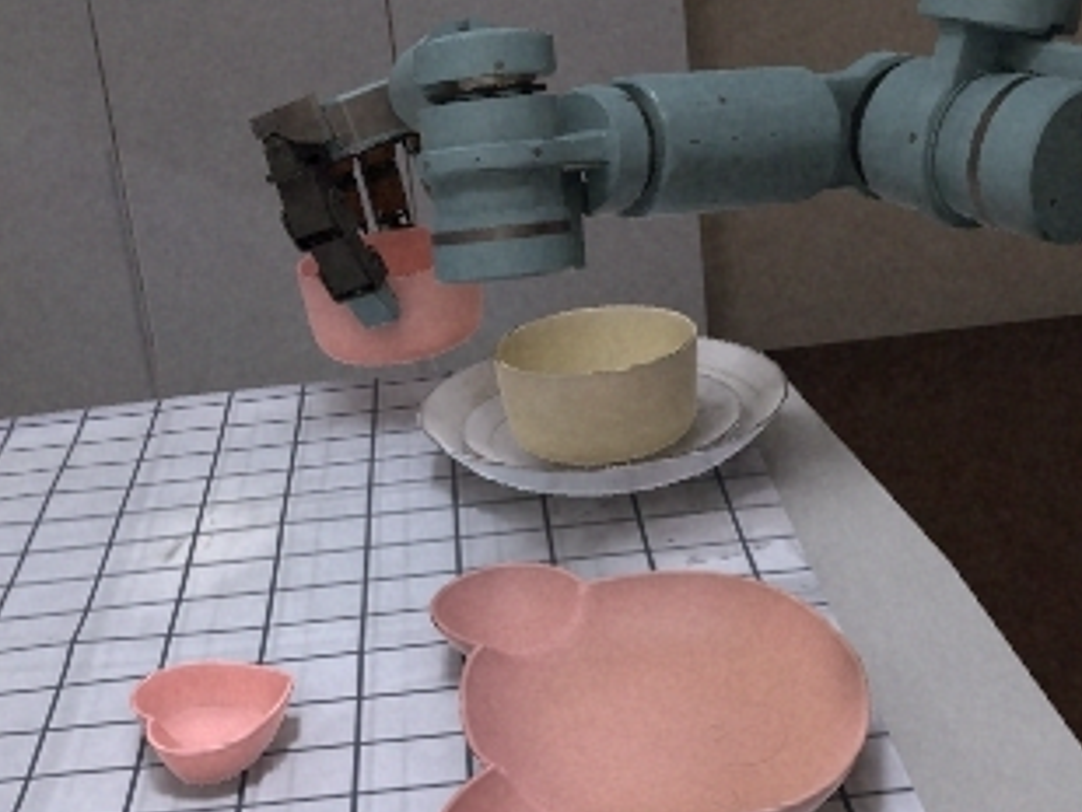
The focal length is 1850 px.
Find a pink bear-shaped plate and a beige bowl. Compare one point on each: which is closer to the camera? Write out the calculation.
Pink bear-shaped plate: at (681, 736), depth: about 72.8 cm
Beige bowl: at (562, 393), depth: about 94.2 cm
Comparison: 72.8 < 94.2
Answer: pink bear-shaped plate
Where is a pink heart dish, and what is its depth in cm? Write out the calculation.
Position in the image: (197, 729)
Edge pixels: (140, 722), (279, 722)
Span in the image = 279 - 140 = 139 px
Physical span: about 5.7 cm
Distance = focal length * physical span / span in the image = 1850 * 5.7 / 139 = 75.9 cm
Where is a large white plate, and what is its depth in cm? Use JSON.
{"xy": [442, 421], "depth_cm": 101.9}
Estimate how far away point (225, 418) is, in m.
1.13
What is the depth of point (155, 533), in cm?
98.7
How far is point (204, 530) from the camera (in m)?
0.98
